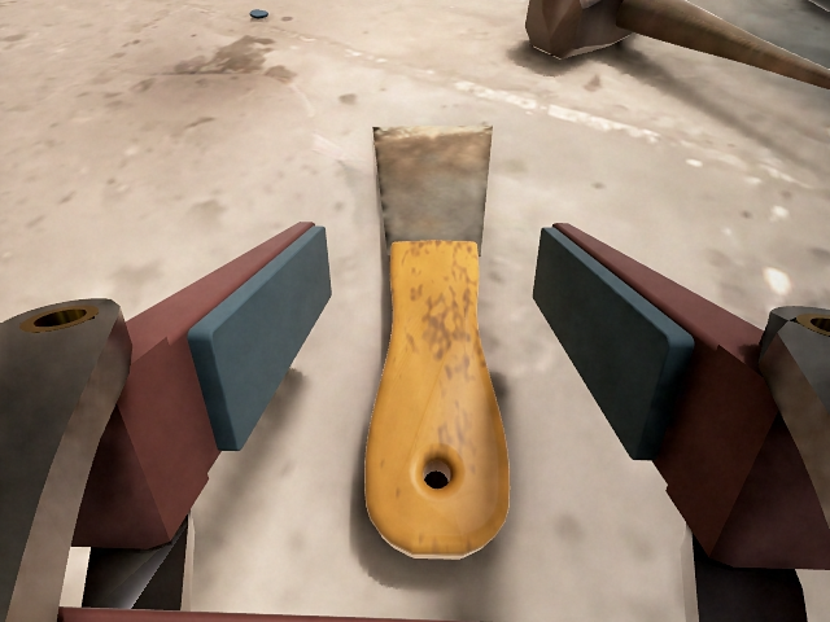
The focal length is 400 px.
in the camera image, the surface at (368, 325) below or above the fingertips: below
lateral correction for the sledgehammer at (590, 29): right
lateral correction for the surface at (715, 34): right
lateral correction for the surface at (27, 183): left
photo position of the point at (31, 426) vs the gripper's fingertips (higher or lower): lower
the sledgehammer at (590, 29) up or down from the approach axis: up
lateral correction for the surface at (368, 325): left
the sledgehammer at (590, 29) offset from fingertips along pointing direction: 16.3 centimeters
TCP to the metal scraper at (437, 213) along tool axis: 5.9 centimeters
